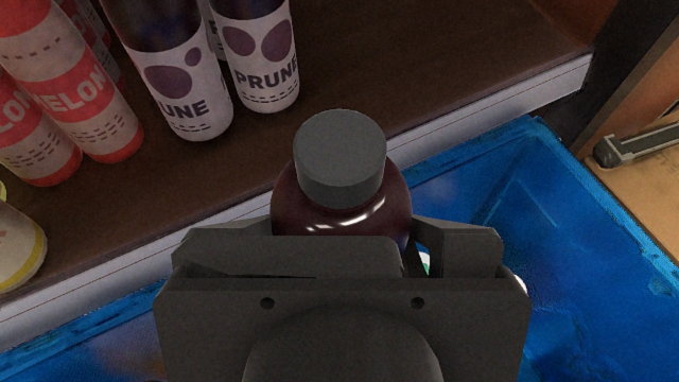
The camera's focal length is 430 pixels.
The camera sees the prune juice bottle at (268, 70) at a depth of 39 centimetres.
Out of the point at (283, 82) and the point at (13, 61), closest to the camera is the point at (13, 61).
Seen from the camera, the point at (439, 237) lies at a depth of 14 centimetres.
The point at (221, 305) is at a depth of 11 centimetres.
